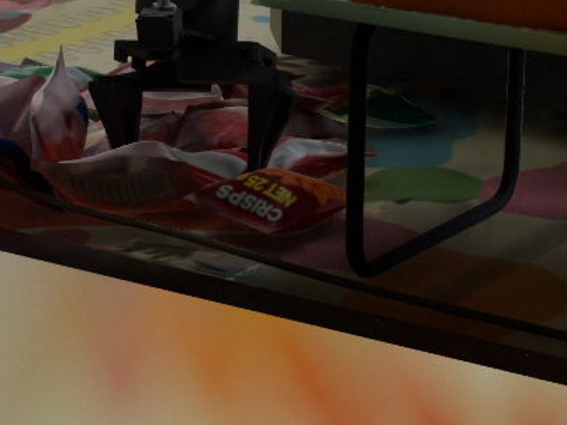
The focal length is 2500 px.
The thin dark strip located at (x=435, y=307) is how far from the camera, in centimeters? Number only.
152

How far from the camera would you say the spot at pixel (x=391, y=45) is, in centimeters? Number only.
197

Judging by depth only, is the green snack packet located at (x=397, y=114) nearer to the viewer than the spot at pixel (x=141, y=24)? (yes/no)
No

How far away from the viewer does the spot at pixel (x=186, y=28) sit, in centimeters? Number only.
171

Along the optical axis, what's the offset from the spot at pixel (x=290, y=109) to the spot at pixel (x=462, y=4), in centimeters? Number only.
-28

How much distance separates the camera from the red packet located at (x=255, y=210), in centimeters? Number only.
165

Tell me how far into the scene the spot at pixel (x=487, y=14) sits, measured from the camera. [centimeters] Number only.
145

